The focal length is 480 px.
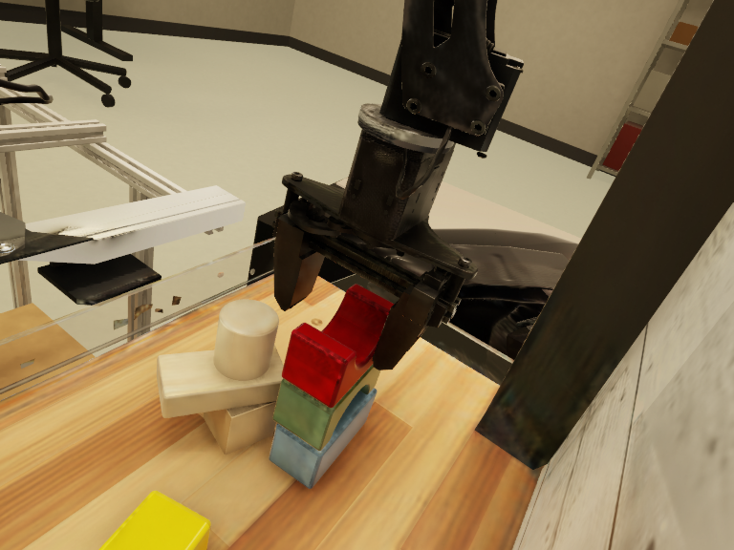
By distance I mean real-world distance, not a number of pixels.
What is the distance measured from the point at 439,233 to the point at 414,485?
40.6cm

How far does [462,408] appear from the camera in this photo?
0.330m

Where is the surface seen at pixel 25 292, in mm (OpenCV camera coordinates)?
(-567, 29, 802)

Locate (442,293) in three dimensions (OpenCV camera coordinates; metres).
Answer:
(0.033, 0.008, 0.215)

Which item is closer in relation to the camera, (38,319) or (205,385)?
(205,385)

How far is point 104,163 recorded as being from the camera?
543 millimetres

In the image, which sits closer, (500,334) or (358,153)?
(358,153)

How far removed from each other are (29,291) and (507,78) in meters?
0.884

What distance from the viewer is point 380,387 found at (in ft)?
1.070

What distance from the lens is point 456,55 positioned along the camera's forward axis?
16.2 cm

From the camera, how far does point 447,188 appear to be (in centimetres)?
87.5

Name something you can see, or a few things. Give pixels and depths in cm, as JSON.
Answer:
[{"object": "white wooden cylinder", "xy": [255, 346], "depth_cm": 22.7}, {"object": "green arch block", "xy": [314, 421], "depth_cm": 22.7}, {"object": "flat wooden block", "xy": [207, 391], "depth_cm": 22.8}, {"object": "red block", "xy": [359, 328], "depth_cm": 25.0}, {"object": "blue block", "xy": [296, 458], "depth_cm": 24.3}]

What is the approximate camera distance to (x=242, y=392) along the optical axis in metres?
0.237

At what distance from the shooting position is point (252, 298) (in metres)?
0.372

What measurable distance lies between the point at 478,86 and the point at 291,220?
0.099 meters

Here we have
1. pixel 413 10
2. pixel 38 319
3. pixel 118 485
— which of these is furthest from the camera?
pixel 38 319

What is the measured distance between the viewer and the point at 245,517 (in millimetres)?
228

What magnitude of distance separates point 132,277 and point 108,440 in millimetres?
175
